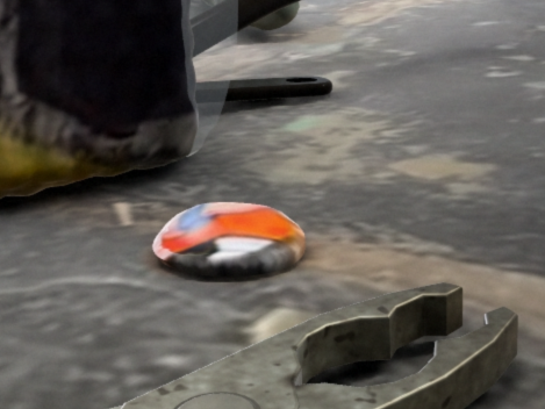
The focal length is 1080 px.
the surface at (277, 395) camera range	171 mm.
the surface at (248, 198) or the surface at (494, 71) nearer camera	The surface at (248, 198).
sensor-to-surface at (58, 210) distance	294 mm.
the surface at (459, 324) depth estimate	208 mm.
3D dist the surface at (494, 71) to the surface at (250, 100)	95 mm.
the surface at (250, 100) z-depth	393 mm.
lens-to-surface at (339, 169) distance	313 mm.
